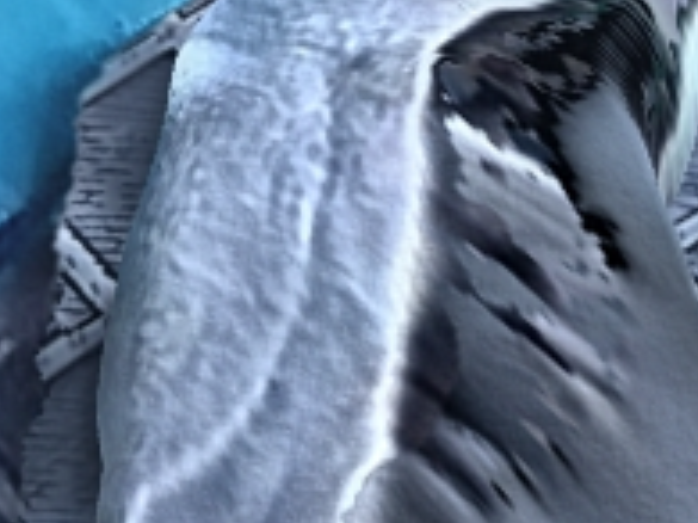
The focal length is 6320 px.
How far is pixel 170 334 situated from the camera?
42.44 inches

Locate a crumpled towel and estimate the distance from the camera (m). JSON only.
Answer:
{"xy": [485, 399], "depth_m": 1.050}

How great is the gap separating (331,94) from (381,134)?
1.6 centimetres

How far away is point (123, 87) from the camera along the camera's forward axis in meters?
1.122

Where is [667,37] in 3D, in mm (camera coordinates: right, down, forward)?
(55, -39, 1096)

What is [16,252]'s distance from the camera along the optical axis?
3.627ft

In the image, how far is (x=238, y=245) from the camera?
1079mm

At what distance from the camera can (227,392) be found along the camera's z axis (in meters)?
1.067

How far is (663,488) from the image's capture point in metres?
1.052

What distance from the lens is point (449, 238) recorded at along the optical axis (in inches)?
41.72

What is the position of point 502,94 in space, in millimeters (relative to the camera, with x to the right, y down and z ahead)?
(26, -28, 1067)

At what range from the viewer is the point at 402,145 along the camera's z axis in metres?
1.066
